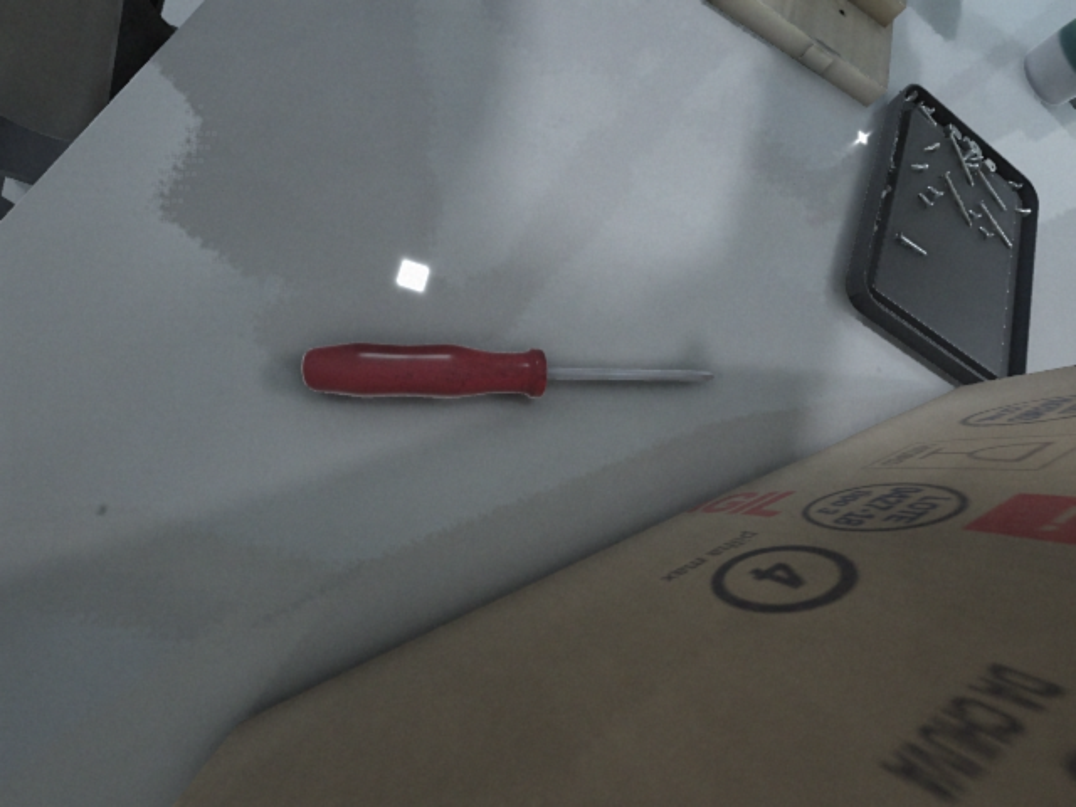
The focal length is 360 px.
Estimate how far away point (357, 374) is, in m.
0.139
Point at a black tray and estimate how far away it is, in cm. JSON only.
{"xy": [970, 305], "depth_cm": 27.5}
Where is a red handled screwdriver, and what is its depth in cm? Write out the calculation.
Position in the image: (525, 369)
Opposite edges: (301, 368), (714, 376)
Apparent span = √((714 − 301)² + (376 − 368)²) = 413 px
True span ≈ 19.4 cm
Distance = focal length × true span ÷ apparent span = 360 × 19.4 ÷ 413 = 16.9 cm
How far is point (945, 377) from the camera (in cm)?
26.7
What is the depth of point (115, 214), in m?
0.145
